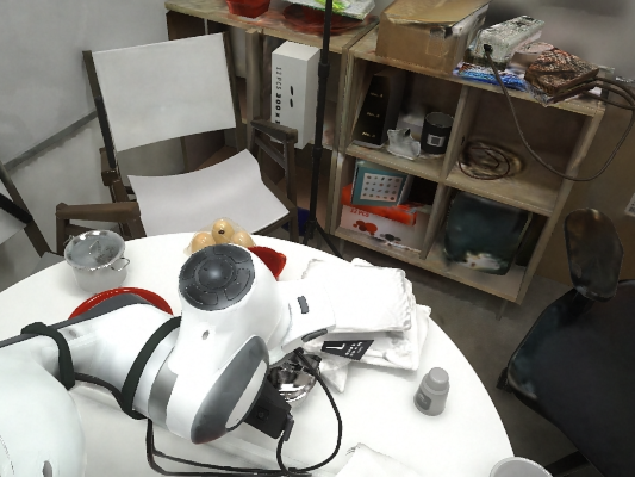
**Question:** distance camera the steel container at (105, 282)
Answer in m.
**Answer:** Approximately 0.94 m.

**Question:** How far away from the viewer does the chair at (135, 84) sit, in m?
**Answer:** Roughly 1.69 m from the viewpoint.

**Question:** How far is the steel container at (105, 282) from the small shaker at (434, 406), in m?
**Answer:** About 0.57 m apart.

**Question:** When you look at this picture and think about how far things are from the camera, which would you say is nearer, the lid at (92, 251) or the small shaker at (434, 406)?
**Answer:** The small shaker is in front.

